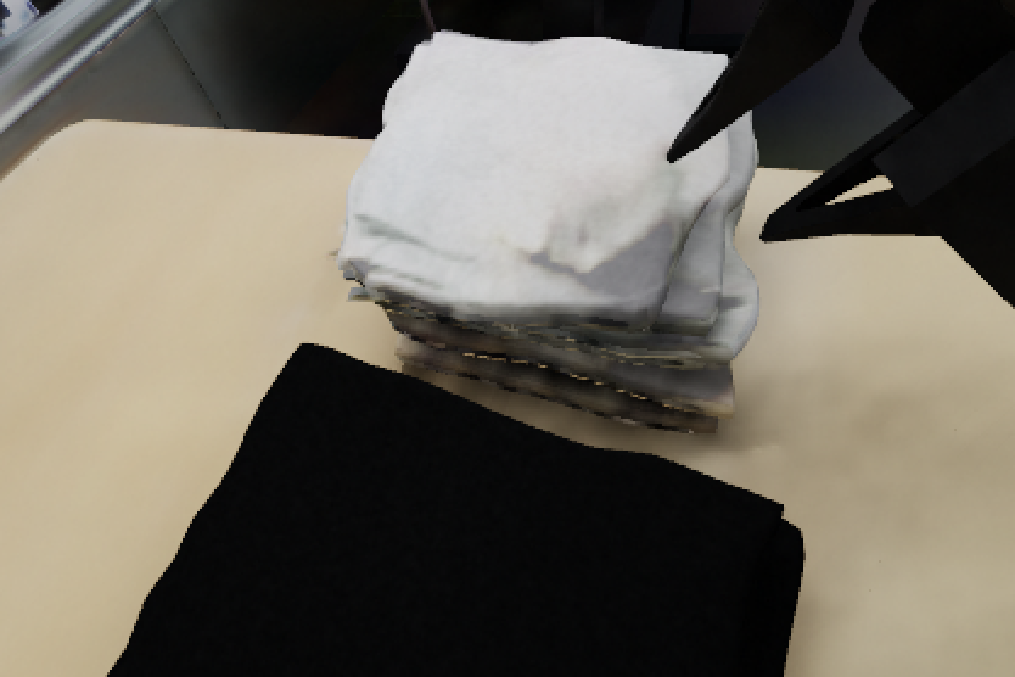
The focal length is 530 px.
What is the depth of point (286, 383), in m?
0.190
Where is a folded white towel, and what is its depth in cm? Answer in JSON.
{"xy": [473, 176], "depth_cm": 23.9}
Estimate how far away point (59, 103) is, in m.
0.596
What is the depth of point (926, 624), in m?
0.199
